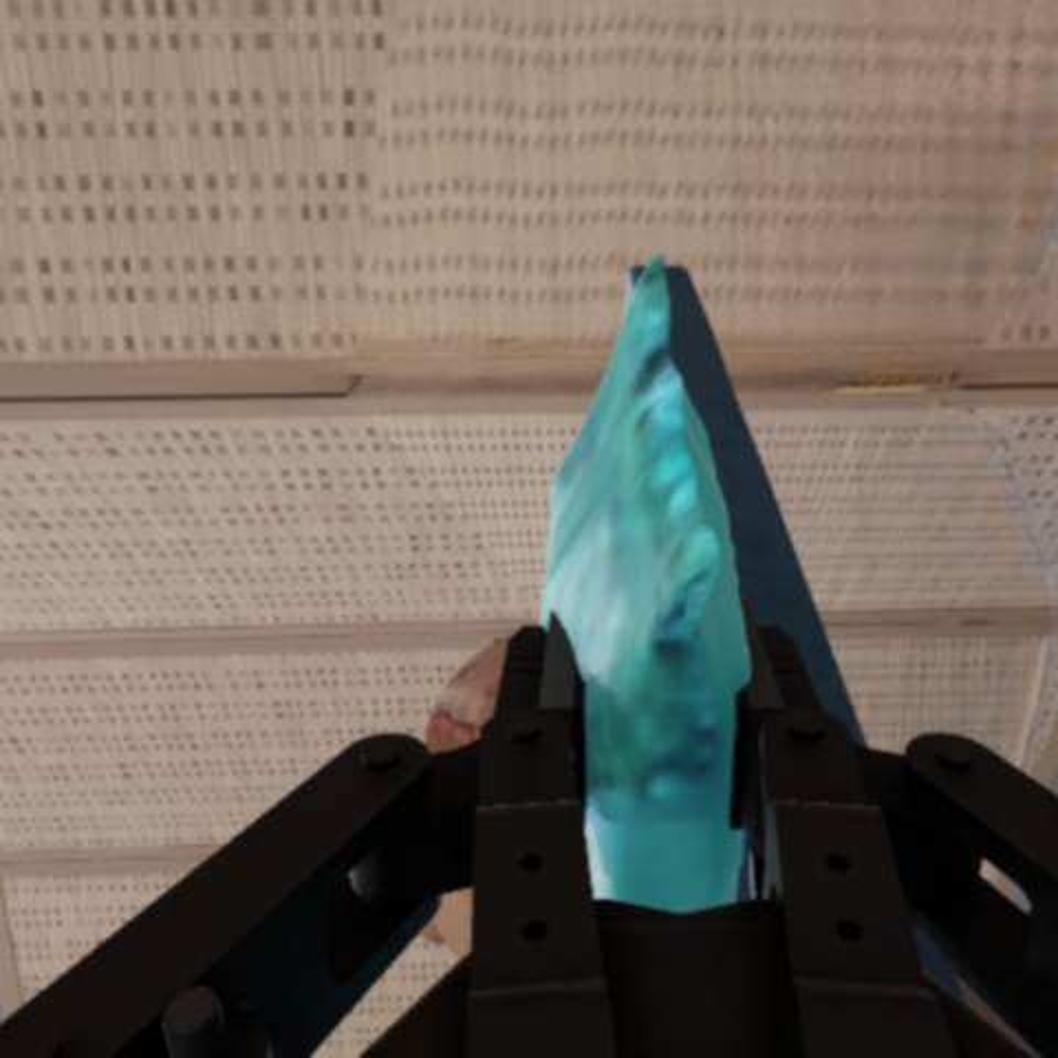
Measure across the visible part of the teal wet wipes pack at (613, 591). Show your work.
Real size ≈ 3.4 cm
Edges: (542, 602), (735, 573)
Size in the image = √((735 - 542)² + (602 - 573)²) = 195 px
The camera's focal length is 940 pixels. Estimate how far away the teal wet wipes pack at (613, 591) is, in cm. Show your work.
Depth = focal length · real size / size in the image = 940 · 3.4 / 195 = 16.4 cm
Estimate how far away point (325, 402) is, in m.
0.795
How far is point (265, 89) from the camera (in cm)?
72.8
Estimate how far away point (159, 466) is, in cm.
87.2
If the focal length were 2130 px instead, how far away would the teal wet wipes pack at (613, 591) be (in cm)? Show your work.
Depth = focal length · real size / size in the image = 2130 · 3.4 / 195 = 37.1 cm
